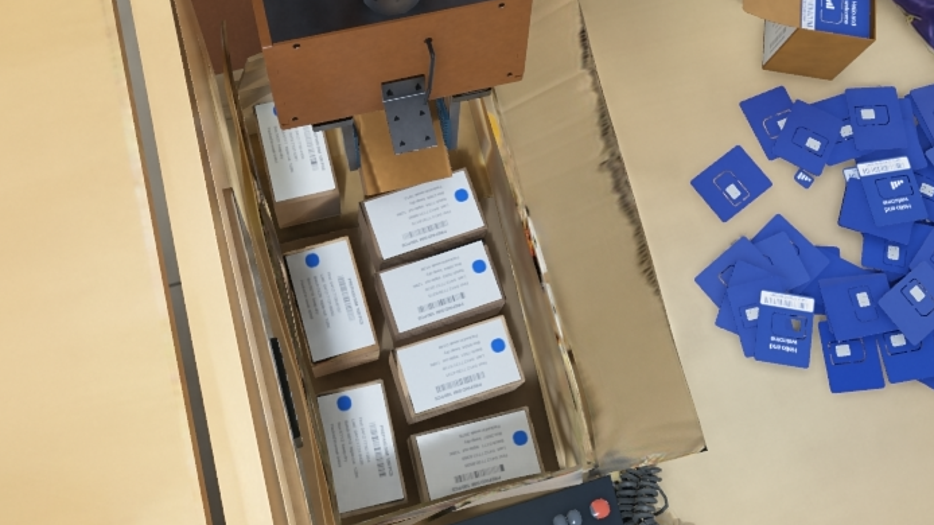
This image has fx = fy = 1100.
Prompt: I'm curious how wide the blue sim card near (785, 151) is. Answer in mm. Reply in plain English.
Response: The blue sim card near (785, 151): about 44 millimetres.

Prompt: Need the packed box near (486, 374)'s length. Answer in mm. Reply in plain English.
Response: 87 millimetres, roughly.

